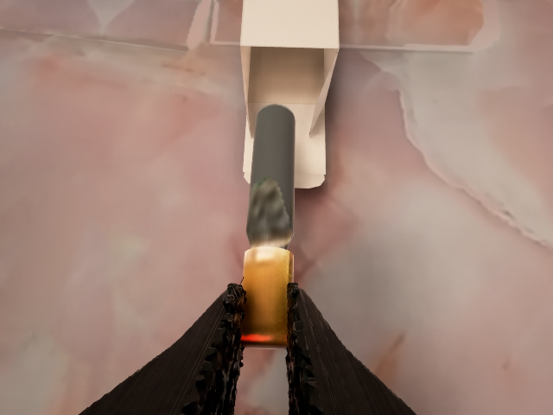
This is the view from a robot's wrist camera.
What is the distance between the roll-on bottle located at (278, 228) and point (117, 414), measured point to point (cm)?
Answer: Somewhere around 7.0 centimetres.
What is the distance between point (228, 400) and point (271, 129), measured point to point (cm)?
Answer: Somewhere around 8.8 centimetres.
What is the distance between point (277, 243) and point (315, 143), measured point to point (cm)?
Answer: Somewhere around 7.6 centimetres.
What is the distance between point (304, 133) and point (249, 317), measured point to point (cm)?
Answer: Somewhere around 10.3 centimetres.
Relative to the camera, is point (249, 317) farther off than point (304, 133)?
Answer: No.
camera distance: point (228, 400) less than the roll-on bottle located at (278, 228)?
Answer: Yes.
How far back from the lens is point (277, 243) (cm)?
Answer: Point (277, 243) sits about 10.6 centimetres away.
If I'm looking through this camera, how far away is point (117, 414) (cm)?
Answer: That's 4.3 centimetres.
